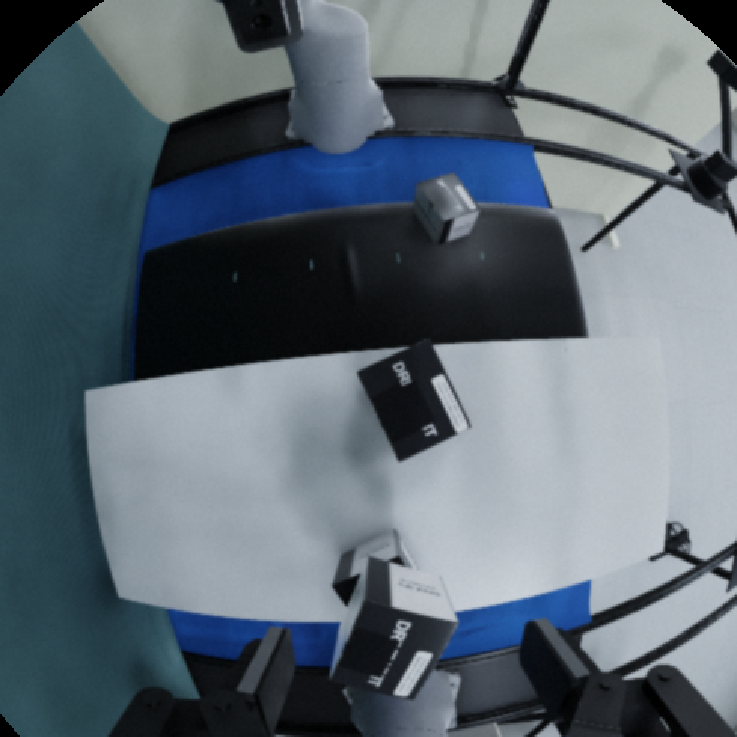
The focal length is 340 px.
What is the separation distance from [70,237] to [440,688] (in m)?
0.829

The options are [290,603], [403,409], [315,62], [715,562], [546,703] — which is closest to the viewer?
[546,703]

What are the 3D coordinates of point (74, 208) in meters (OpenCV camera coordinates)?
(-0.429, -0.249, 0.328)

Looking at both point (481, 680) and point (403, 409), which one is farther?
point (481, 680)

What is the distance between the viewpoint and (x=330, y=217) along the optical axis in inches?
15.17

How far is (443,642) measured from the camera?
118 millimetres

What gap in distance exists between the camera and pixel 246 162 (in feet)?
1.585

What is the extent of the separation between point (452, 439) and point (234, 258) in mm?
327

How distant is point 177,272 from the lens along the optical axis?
1.258 feet

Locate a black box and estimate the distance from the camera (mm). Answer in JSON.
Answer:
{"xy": [428, 407], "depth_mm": 188}

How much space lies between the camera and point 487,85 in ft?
1.615

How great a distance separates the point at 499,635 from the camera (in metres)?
0.363

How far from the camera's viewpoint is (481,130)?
1.619ft

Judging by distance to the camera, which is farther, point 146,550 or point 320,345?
point 320,345

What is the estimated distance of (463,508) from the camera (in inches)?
9.02

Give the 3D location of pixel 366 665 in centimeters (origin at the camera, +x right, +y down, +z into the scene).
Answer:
(-0.2, 14.1, 11.7)

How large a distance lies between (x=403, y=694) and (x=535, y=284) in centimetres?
40.7

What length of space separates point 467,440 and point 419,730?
1.183 ft
